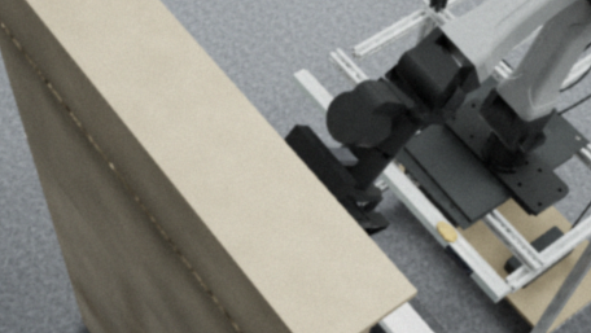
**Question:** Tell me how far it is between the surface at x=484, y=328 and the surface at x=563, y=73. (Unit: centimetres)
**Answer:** 88 cm.

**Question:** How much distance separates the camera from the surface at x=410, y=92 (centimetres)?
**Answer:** 112 cm.

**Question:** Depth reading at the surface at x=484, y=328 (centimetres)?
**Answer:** 203 cm.

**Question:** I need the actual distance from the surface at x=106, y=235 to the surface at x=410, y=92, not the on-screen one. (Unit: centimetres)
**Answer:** 45 cm.

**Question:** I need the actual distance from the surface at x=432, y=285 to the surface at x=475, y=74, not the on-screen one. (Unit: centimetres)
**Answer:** 105 cm.

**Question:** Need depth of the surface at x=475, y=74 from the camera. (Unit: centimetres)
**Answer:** 109 cm.

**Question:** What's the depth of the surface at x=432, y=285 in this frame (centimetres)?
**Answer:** 207 cm.

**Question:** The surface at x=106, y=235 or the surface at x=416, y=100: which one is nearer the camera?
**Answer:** The surface at x=416, y=100.

